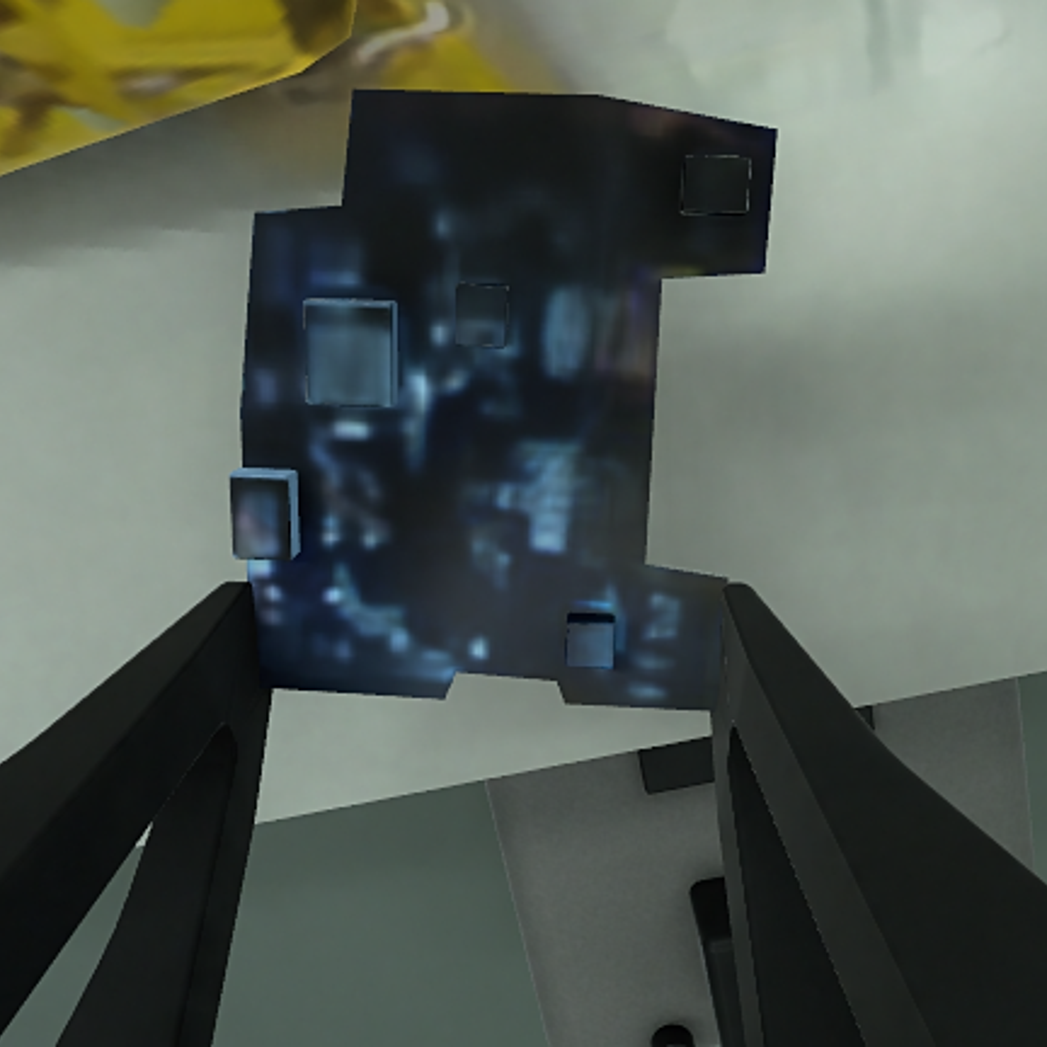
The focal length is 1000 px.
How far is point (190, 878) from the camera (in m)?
0.09
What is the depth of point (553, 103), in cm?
9.2
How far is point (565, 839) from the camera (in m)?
0.86
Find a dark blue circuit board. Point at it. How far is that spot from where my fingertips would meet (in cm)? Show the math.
Where the fingertips would meet: pixel (489, 620), depth ≈ 11.0 cm
Dark blue circuit board: pixel (505, 454), depth ≈ 10.0 cm
Ahead = object depth - fingertip depth = 10.0 - 11.0 = -1.0 cm
Right of the fingertips ≈ 0.2 cm
Down from the fingertips ≈ -1.8 cm
Total distance = √(ahead² + right² + down²) = √((-1.0)² + 0.2² + (-1.8)²) = 2.1 cm
